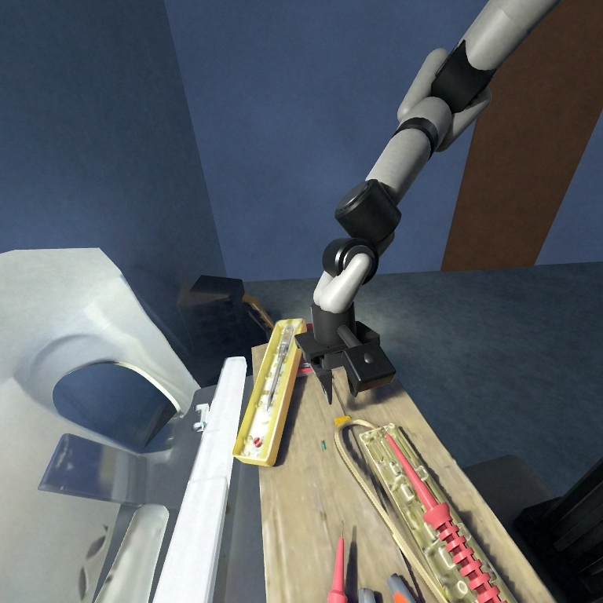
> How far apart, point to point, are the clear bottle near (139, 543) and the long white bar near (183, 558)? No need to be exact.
About 0.06 meters apart.
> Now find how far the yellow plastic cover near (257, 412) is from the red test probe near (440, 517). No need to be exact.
Straight line: 0.27 meters.
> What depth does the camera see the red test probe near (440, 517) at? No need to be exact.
0.26 meters.
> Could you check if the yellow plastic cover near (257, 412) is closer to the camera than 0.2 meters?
no
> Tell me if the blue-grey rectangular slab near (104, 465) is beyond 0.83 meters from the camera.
no
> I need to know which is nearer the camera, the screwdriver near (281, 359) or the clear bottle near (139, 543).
It's the clear bottle.
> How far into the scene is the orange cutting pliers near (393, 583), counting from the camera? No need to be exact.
Roughly 0.24 meters from the viewpoint.
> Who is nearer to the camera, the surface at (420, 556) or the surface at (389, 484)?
The closer one is the surface at (420, 556).
